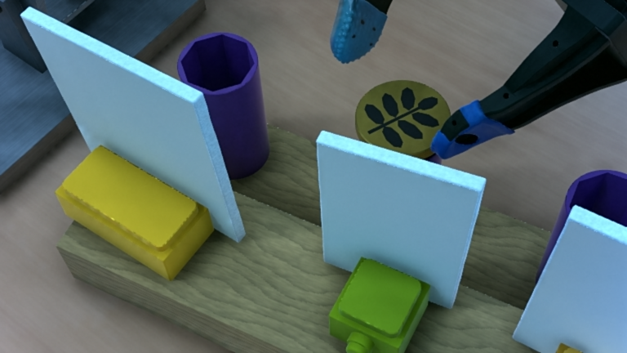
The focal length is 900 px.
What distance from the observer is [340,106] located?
1.588ft

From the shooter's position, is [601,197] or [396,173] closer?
[396,173]

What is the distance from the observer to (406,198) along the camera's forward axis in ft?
1.056

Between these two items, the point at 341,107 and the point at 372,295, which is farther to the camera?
the point at 341,107

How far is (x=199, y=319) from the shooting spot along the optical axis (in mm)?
395

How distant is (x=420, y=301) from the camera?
0.364m

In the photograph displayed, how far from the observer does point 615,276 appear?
0.959 feet

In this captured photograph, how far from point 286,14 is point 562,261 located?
271 millimetres

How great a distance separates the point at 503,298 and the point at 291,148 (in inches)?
5.15

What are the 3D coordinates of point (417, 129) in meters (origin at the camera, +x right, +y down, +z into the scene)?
(0.043, -0.019, 0.371)

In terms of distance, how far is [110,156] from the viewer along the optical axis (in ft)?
1.324

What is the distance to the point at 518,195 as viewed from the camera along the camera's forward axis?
17.70 inches

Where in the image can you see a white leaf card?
(385, 216)

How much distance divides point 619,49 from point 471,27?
0.197 meters

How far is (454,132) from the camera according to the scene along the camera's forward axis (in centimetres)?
34.5

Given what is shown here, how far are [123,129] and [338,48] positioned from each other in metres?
0.097

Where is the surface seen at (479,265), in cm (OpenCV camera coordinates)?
(7.8, 4.1, 42.0)
